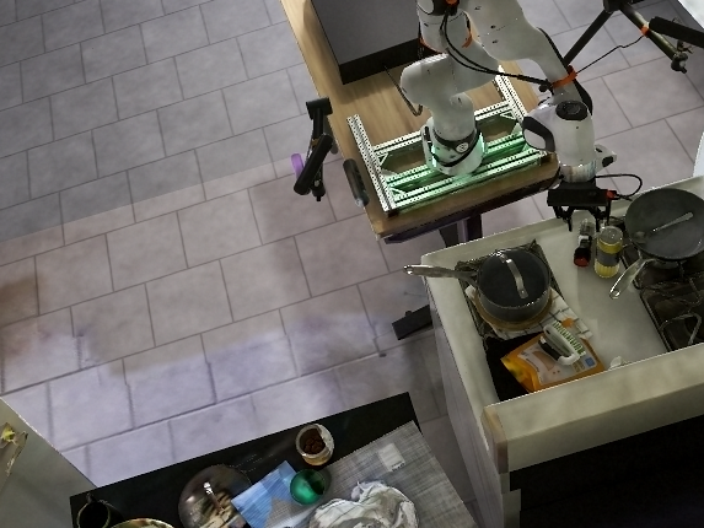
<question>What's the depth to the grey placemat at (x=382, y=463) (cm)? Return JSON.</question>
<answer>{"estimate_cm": 218}</answer>
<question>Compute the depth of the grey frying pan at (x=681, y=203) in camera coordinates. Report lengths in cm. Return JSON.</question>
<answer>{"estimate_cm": 220}</answer>
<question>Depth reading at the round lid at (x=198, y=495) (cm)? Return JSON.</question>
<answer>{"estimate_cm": 219}</answer>
